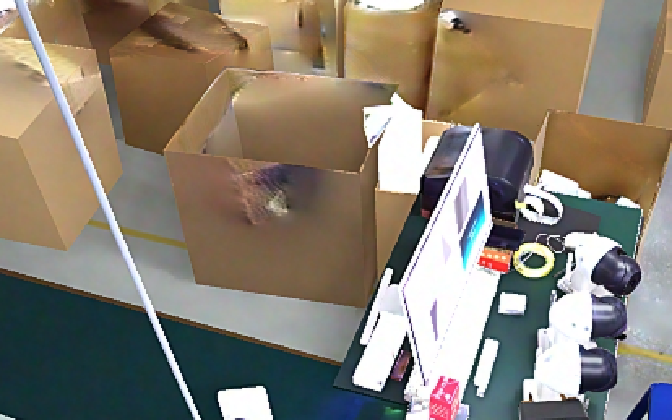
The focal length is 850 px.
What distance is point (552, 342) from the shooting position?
6.414 ft

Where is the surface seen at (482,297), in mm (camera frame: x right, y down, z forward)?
(379, 226, 2163)

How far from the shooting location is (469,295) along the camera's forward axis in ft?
7.098

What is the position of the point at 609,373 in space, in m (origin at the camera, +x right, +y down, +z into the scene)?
(0.592, 0.354, 1.780)

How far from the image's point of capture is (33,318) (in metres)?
2.231

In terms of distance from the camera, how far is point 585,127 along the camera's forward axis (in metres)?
2.896

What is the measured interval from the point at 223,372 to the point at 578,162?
158.4 centimetres

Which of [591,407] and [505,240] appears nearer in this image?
[591,407]

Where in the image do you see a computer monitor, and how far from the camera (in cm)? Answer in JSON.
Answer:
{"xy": [426, 281], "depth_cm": 176.8}

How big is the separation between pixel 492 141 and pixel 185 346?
979 millimetres

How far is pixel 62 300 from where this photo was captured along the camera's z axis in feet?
7.443

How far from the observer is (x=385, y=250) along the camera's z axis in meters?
2.863

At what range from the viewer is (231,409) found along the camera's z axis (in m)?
1.902

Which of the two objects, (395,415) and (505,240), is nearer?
(395,415)

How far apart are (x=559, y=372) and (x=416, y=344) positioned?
32.4 centimetres

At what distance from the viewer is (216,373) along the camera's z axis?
2.070 m

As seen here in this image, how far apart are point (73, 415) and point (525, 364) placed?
1068mm
